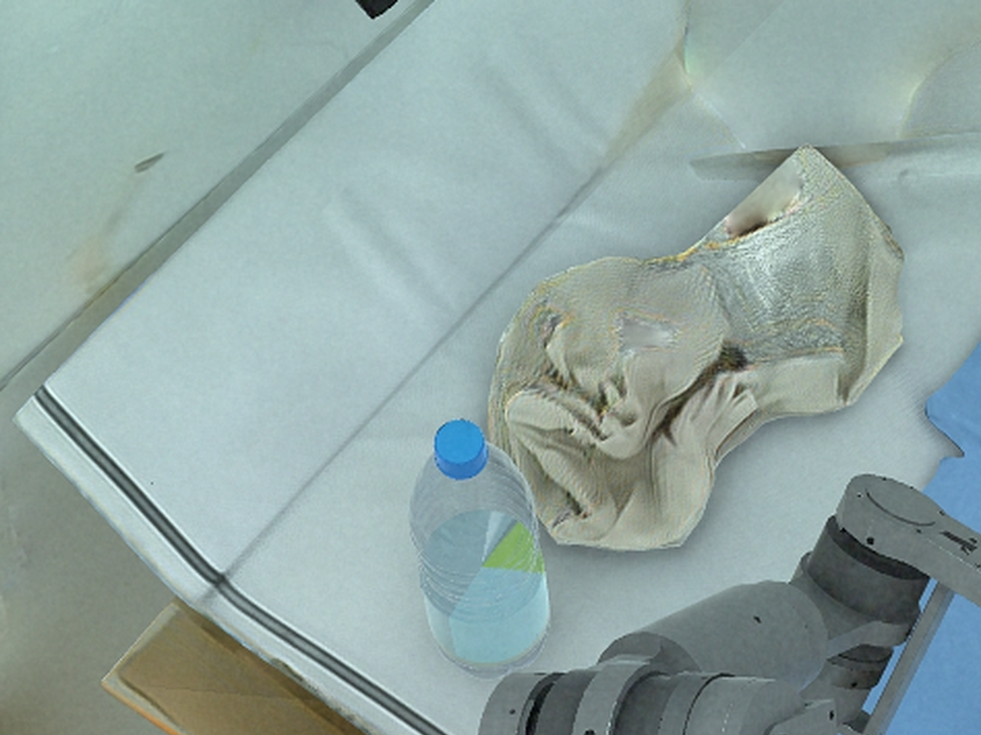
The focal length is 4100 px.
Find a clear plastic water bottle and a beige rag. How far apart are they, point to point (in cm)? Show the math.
Clear plastic water bottle: pixel (466, 524), depth ~ 251.5 cm
Beige rag: pixel (677, 344), depth ~ 277.3 cm
Offset in the image plane ~ 17.2 cm
Depth offset = 277.3 - 251.5 = 25.8 cm
Straight-line distance = sqrt(offset in the image plane**2 + depth offset**2) = sqrt(17.2**2 + 25.8**2) = 31.0 cm
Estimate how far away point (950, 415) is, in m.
2.81
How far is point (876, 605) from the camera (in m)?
2.38
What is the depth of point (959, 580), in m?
2.36
